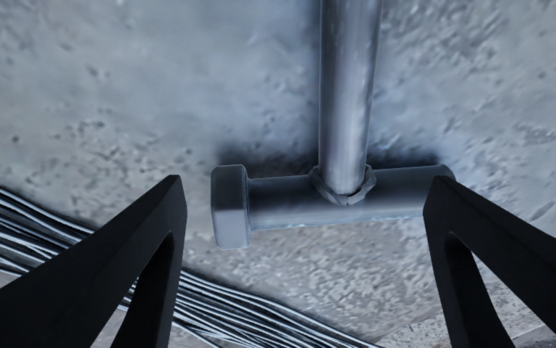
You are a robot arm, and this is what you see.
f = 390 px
The camera is separated from pixel (271, 338) by 356 millimetres.
The z-distance from the camera to pixel (465, 291) is 90 millimetres.
In camera coordinates, the silver wire at (271, 333) has a depth of 339 millimetres.
